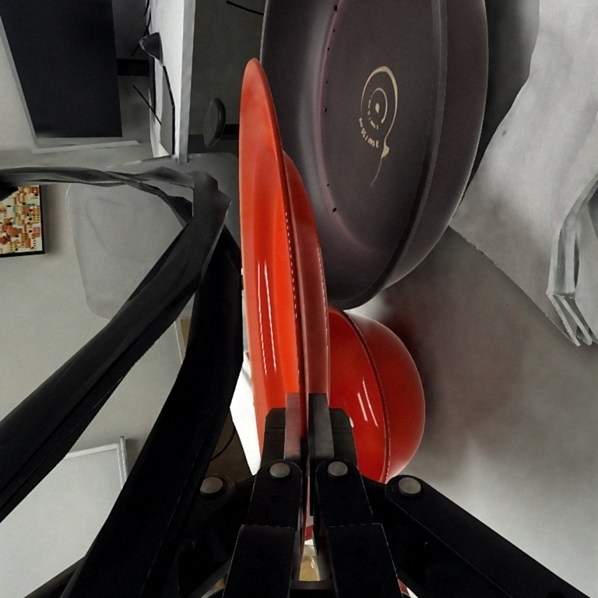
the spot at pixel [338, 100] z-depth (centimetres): 44.2
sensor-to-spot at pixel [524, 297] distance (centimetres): 26.8
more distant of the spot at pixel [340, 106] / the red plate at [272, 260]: spot at pixel [340, 106]
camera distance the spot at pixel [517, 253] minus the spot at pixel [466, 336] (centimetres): -8.4
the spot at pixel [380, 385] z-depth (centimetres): 32.2
